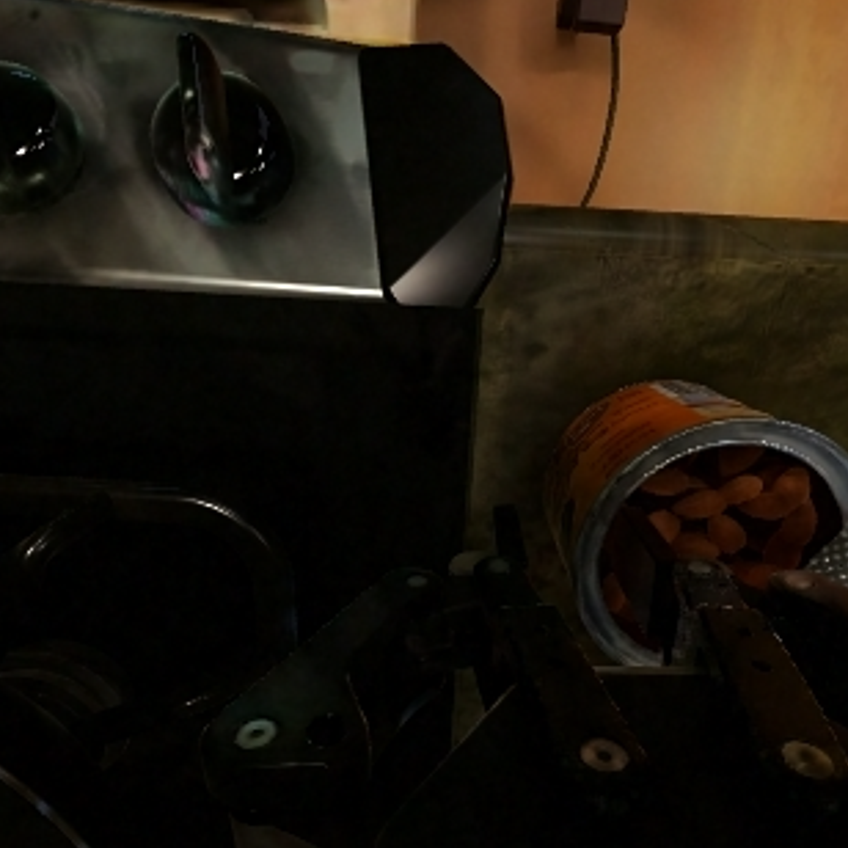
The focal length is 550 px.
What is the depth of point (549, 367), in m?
0.20
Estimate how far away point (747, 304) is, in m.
0.19
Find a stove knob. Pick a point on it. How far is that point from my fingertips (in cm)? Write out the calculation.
Where the fingertips would meet: pixel (565, 535), depth: about 17.2 cm
Stove knob: pixel (229, 169), depth: about 17.5 cm
Ahead = object depth - fingertip depth = 17.5 - 17.2 = 0.3 cm
Right of the fingertips: about -10.5 cm
Down from the fingertips: about -11.5 cm
Total distance = sqrt(ahead^2 + right^2 + down^2) = sqrt(0.3^2 + (-10.5)^2 + (-11.5)^2) = 15.6 cm
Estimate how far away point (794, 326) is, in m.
0.20
